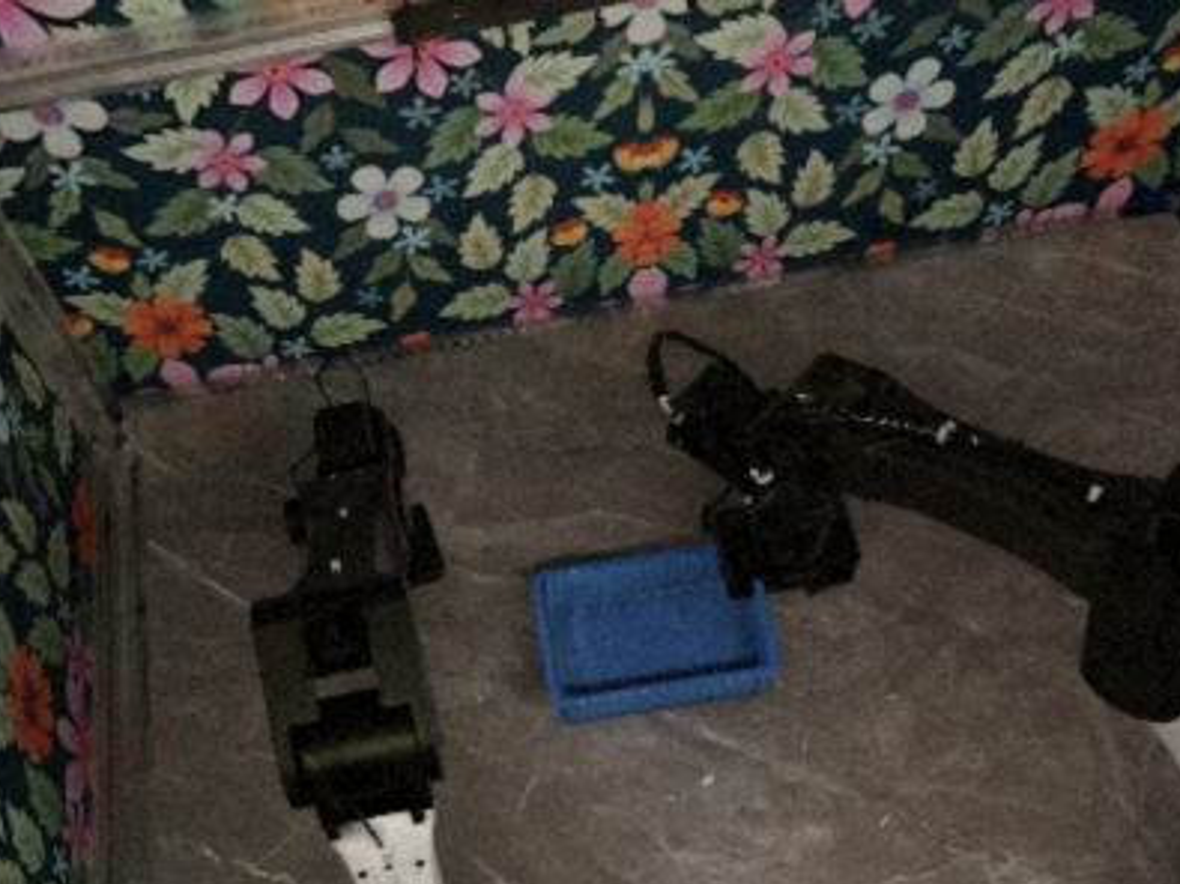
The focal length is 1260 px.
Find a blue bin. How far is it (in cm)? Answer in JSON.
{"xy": [616, 652], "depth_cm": 114.0}
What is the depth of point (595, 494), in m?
1.226
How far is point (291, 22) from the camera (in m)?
0.975
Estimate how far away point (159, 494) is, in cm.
127.2
